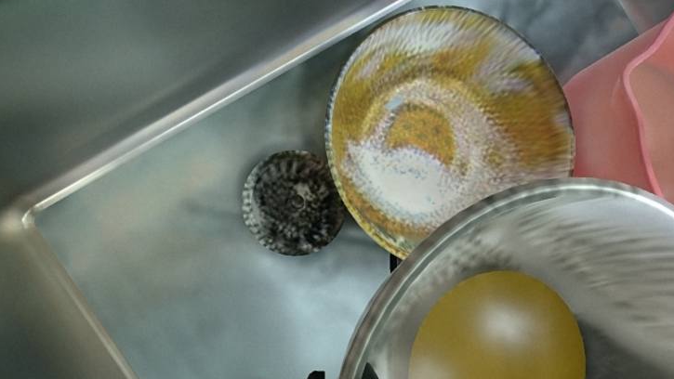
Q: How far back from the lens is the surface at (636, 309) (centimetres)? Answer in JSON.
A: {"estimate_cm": 13.9}
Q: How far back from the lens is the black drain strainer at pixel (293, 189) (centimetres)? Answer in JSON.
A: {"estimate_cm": 33.0}
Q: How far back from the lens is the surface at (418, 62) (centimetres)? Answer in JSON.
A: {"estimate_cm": 35.5}
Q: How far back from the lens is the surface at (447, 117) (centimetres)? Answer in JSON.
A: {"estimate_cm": 36.7}
